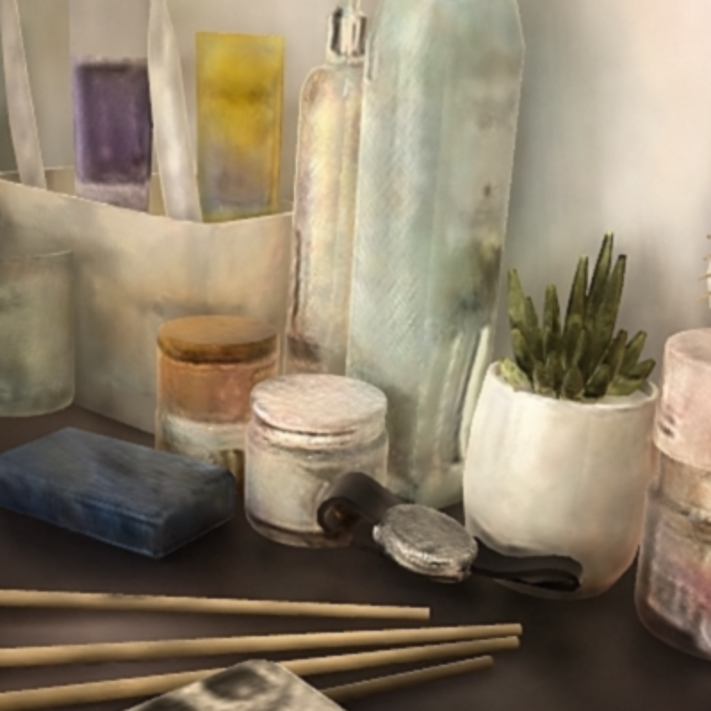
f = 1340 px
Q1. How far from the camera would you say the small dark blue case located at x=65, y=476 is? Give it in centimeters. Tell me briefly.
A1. Depth: 52.3 centimetres.

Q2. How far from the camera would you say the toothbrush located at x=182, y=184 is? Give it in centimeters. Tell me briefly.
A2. Depth: 59.6 centimetres.

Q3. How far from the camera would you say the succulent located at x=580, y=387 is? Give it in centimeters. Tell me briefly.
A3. Depth: 46.5 centimetres.

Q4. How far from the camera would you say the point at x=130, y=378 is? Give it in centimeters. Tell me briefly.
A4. Depth: 63.2 centimetres.

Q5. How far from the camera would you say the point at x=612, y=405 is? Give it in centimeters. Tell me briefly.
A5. Depth: 46.9 centimetres.

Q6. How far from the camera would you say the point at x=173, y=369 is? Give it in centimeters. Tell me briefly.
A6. Depth: 55.9 centimetres.

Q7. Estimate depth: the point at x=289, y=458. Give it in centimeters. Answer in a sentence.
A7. It's roughly 51.1 centimetres from the lens.

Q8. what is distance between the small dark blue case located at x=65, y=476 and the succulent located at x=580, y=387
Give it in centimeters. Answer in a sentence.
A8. They're about 20.3 centimetres apart.

